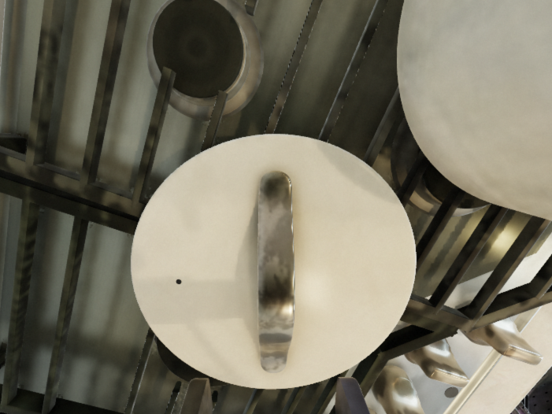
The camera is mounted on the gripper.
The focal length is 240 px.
wrist cam: the hob knob at 406,408 above or below the jaws' center line, how far
Give it in centimetres.
down: 15.0
distance left right from fingers to the hob knob at 406,408 (centimetres)?
right: 13.2
How should the TCP move vertically in its camera image, up or down, to point straight at the cream pot lid at 264,291?
up
How does the arm need to move the fingertips, in the gripper frame, to reach point 235,99 (centimetres)?
left: 2.7, then up: 13.1, then forward: 12.4
gripper cam: up or down to line up with point 26,63?
up
What's the distance between the gripper's fingertips and point 35,265 (centimetres)? Just the number.
25.5
